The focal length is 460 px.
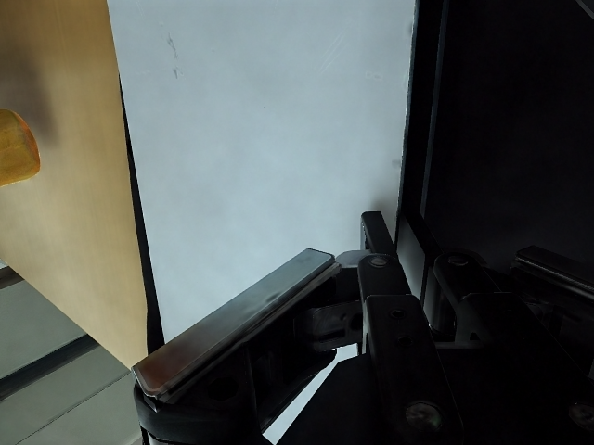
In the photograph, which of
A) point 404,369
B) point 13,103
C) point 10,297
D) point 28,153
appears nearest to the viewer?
point 404,369

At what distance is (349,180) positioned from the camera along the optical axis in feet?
0.565

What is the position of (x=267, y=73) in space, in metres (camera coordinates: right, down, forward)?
(-0.012, -0.060, 0.185)

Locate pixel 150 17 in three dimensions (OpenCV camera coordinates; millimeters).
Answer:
(-74, -105, 233)

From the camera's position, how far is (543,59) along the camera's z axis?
0.427 ft

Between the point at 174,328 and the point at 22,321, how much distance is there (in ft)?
1.779

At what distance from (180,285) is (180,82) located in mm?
139

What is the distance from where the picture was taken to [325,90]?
16.7cm

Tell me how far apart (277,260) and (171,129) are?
0.098 metres

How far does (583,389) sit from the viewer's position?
76 millimetres

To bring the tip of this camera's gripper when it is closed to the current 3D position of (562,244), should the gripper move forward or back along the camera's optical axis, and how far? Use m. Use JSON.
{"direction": "back", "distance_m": 0.024}

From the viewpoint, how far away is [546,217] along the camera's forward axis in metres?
0.145

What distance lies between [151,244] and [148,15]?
6.00 inches

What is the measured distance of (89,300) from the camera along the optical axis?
0.504 metres

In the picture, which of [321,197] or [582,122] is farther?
[321,197]

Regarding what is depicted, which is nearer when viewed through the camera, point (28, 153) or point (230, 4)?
point (230, 4)

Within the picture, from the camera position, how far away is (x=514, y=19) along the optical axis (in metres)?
0.135

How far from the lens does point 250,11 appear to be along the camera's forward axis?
181mm

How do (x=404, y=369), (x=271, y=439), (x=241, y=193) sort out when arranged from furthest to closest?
1. (x=271, y=439)
2. (x=241, y=193)
3. (x=404, y=369)

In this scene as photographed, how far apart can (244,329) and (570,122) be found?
0.355ft

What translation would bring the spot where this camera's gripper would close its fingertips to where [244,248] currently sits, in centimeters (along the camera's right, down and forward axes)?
(-6.2, 0.9, 6.7)

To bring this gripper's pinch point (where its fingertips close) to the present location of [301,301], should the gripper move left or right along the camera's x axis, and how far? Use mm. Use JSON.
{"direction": "left", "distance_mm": 33}

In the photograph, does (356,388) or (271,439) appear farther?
(271,439)

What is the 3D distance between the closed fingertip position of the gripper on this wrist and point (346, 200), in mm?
21

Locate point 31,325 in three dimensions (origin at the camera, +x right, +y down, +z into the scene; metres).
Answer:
(-0.439, 0.171, 0.756)

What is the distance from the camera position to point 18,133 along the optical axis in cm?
38.2

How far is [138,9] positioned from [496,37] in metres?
0.182
